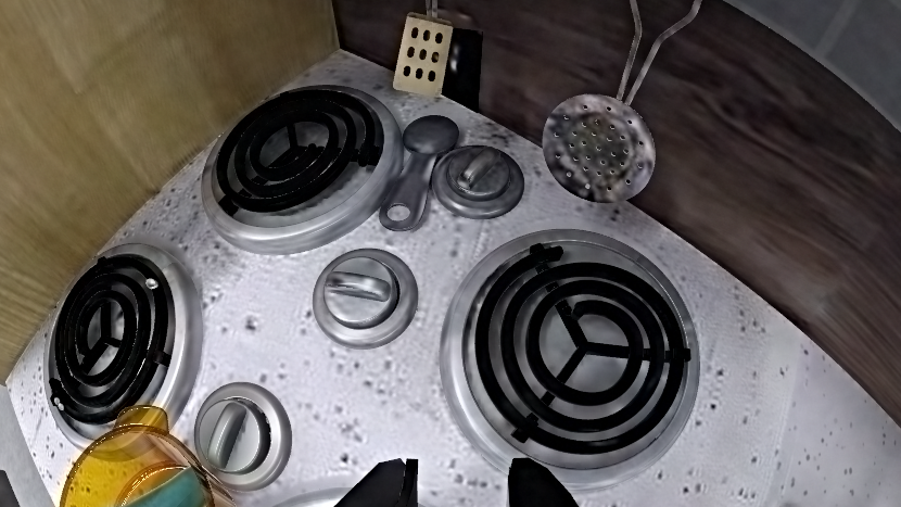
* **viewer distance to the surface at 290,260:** 8.4 inches
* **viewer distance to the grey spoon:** 9.2 inches
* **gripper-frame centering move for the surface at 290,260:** left: 3.7 inches, up: 2.5 inches
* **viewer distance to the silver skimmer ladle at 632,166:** 6.0 inches
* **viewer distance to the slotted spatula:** 7.2 inches
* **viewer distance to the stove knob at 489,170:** 9.1 inches
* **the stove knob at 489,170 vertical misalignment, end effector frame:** up: 4.5 inches
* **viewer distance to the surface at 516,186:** 9.3 inches
